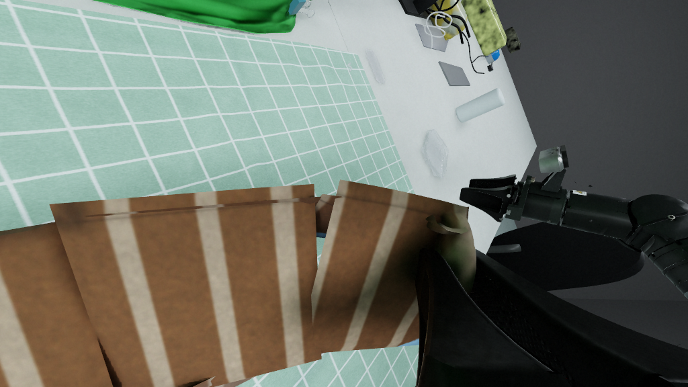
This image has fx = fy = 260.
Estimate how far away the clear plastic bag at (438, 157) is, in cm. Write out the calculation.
True span: about 12.3 cm
Edge pixels: (425, 135), (446, 171)
Span in pixels = sqrt((446 - 425)^2 + (171 - 135)^2) = 42 px
Distance = focal length * true span / span in pixels = 260 * 12.3 / 42 = 76.1 cm
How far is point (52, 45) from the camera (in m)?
0.237
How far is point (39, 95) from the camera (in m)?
0.224
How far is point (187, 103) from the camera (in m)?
0.309
